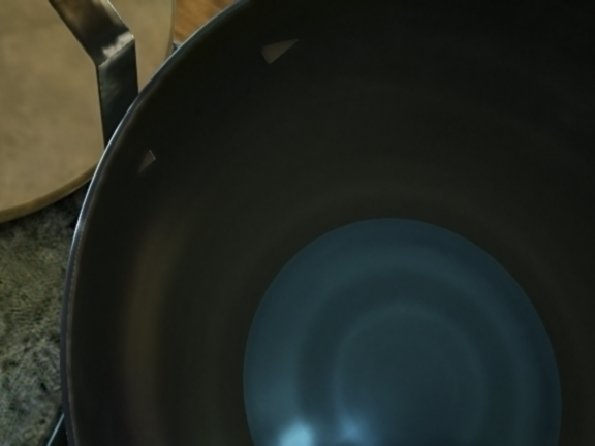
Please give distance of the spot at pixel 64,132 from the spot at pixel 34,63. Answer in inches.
1.1

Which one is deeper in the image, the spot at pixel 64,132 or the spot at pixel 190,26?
spot at pixel 190,26

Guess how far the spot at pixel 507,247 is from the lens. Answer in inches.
19.4

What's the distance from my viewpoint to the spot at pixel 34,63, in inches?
18.7

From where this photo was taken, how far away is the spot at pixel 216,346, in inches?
17.4

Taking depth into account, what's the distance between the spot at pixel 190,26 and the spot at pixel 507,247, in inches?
43.5

